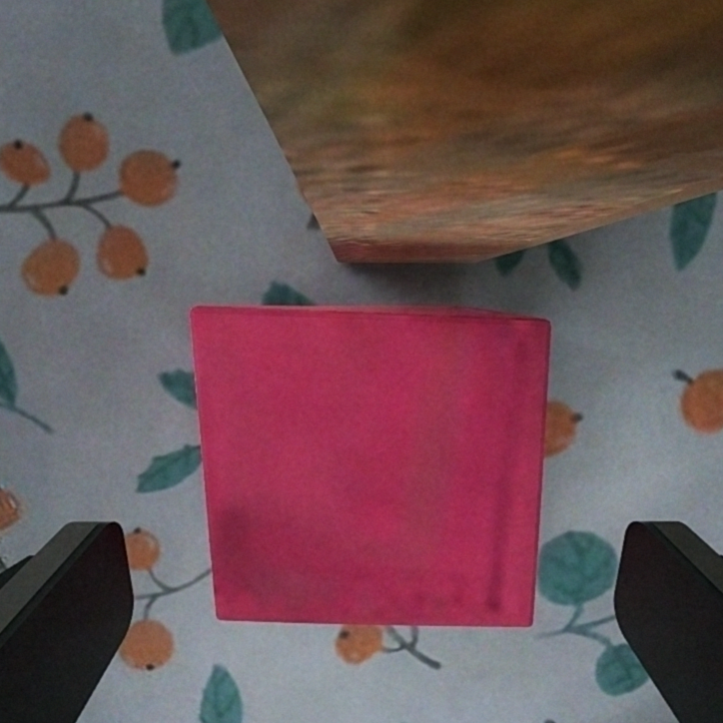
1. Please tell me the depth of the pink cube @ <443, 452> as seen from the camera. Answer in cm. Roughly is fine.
about 10 centimetres
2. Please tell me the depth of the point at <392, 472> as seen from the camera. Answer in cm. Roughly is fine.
about 10 centimetres
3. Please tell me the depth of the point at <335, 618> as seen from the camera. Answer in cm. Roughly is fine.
about 11 centimetres
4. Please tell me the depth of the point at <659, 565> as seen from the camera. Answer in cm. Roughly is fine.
about 7 centimetres
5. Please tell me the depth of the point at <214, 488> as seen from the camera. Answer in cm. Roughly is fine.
about 10 centimetres
